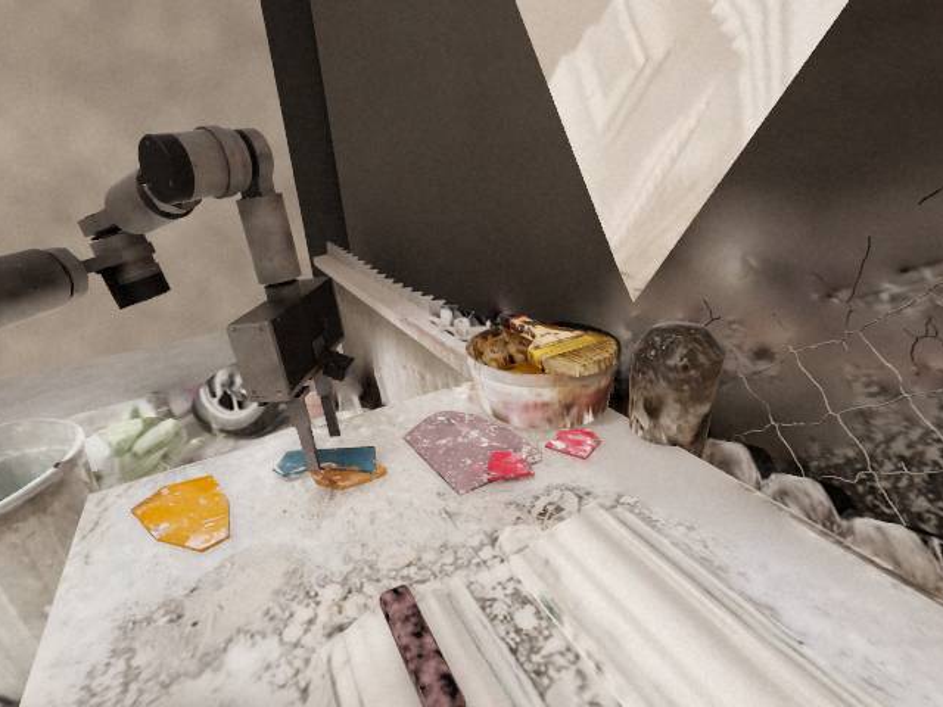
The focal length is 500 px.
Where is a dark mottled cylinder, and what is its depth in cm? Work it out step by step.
Location: (684, 373)
Edges: (659, 444), (685, 321)
Apparent span = sqrt((685 - 659)**2 + (444 - 321)**2) = 126 px
Real span ~ 13.8 cm
Distance = focal length * real span / apparent span = 500 * 13.8 / 126 = 54.8 cm
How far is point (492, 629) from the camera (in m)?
0.36
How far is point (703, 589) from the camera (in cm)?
36.4
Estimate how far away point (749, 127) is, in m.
0.40
